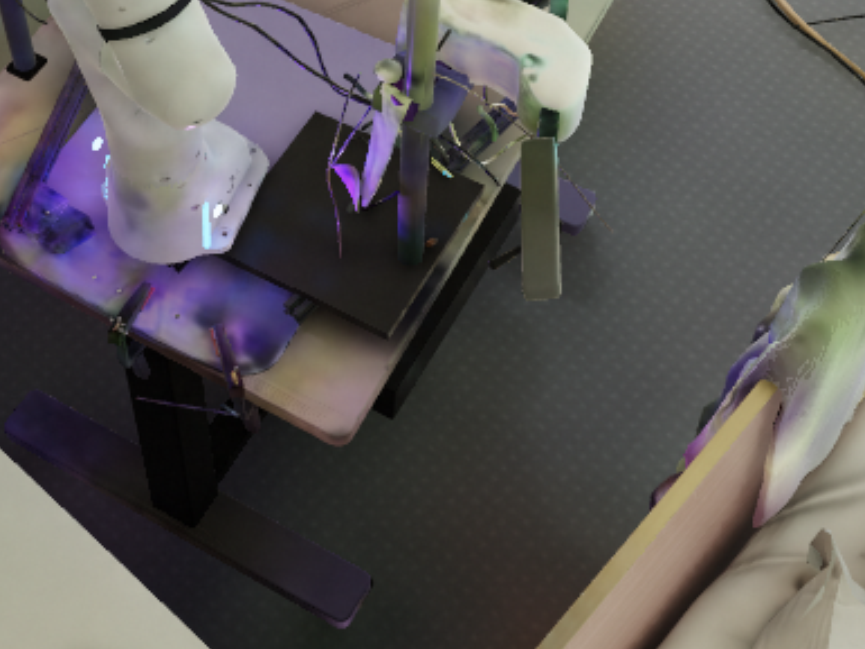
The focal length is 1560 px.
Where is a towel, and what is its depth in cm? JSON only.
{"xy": [814, 378], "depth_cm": 156.1}
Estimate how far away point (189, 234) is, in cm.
187.9
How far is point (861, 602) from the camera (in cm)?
165.9
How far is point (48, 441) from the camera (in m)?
2.50
